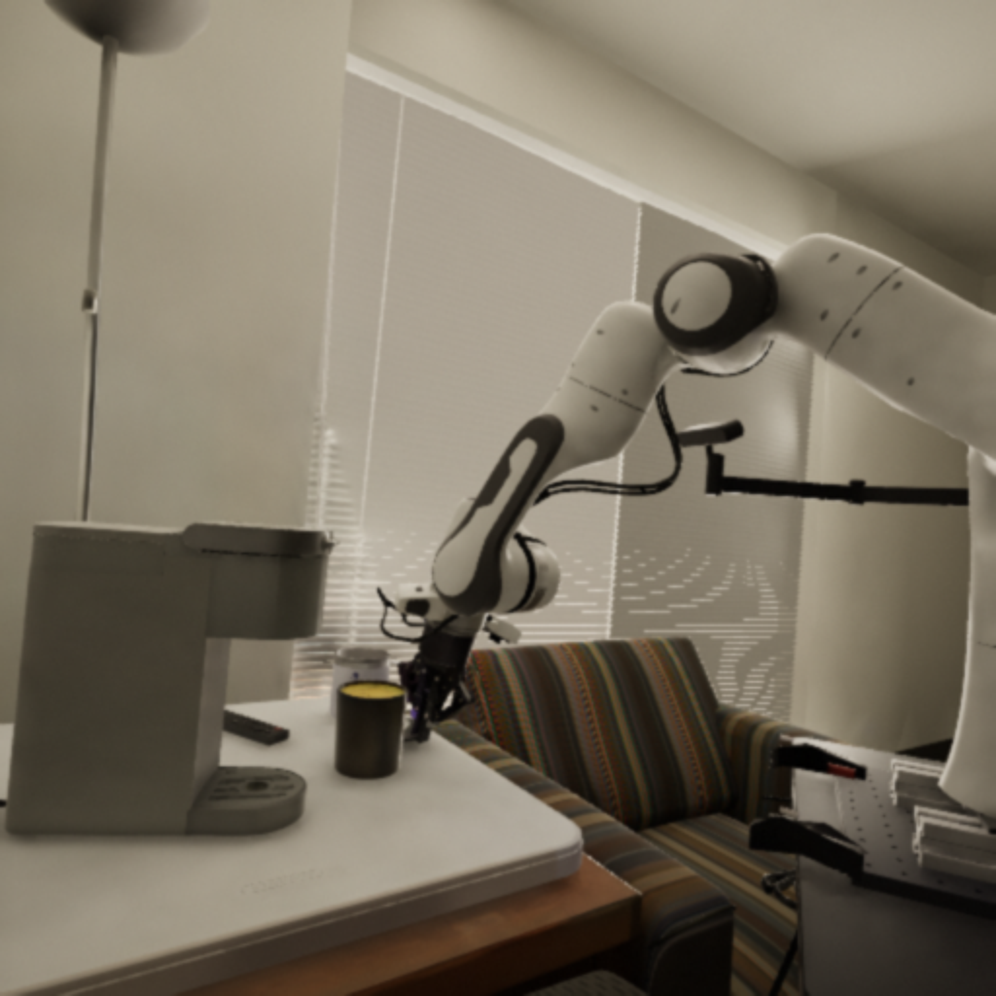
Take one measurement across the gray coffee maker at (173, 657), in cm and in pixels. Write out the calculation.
True size ~ 30.0 cm
Edges: (157, 836), (186, 527)
Apparent size = sqrt((186 - 157)**2 + (836 - 527)**2) = 310 px
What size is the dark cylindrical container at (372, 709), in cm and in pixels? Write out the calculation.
True size ~ 13.2 cm
Edges: (367, 779), (373, 679)
Apparent size = sqrt((373 - 367)**2 + (779 - 679)**2) = 100 px
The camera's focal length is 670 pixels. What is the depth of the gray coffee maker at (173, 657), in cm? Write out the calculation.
Depth = focal length * true size / apparent size = 670 * 30.0 / 310 = 64.8 cm
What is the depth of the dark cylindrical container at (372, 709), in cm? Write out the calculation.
Depth = focal length * true size / apparent size = 670 * 13.2 / 100 = 88.4 cm
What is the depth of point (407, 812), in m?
0.744
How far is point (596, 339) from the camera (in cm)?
77.2
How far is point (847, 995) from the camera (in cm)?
40.9
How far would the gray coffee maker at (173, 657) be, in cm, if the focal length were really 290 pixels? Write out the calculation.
Depth = focal length * true size / apparent size = 290 * 30.0 / 310 = 28.1 cm
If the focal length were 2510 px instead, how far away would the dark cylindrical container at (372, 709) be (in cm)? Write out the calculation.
Depth = focal length * true size / apparent size = 2510 * 13.2 / 100 = 331.3 cm
